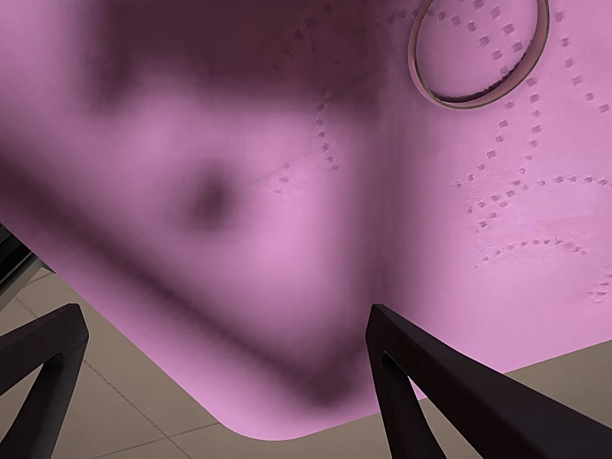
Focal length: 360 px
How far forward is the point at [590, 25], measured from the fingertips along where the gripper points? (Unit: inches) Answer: 5.1 inches
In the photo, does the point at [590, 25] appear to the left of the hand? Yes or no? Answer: no
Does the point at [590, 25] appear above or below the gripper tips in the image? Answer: above
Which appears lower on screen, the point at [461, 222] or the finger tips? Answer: the finger tips
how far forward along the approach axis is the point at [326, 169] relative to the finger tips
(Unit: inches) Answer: 5.3 inches
